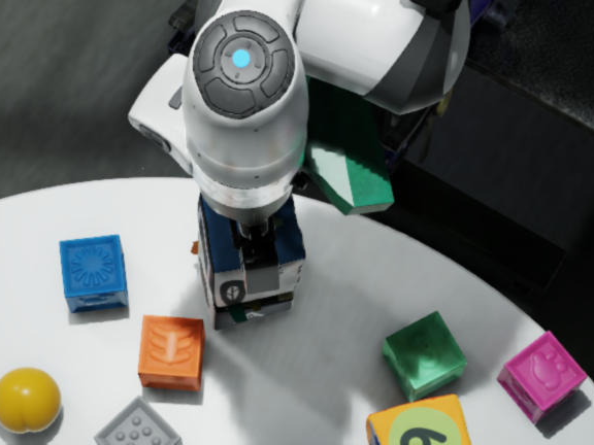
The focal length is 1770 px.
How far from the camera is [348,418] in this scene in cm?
159.5

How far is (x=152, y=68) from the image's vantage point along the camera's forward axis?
2.510 metres

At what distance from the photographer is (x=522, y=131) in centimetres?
248.8

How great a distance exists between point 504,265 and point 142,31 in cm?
63.3

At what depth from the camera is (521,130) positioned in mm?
2489

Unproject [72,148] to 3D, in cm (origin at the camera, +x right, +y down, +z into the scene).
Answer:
(-31.3, -10.3, 246.8)

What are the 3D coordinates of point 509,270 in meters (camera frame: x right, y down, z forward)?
(0.278, 0.063, 2.307)

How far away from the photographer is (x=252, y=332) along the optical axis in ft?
5.314

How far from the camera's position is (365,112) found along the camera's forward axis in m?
1.338

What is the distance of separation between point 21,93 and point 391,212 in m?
0.548

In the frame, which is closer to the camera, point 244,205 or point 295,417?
point 244,205

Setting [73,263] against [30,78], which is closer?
[73,263]

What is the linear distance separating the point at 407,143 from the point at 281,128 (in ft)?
1.664

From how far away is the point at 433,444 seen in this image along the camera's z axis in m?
1.507

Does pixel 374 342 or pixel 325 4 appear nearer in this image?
pixel 325 4

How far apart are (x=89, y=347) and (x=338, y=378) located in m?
0.229

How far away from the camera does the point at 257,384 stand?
160.4cm
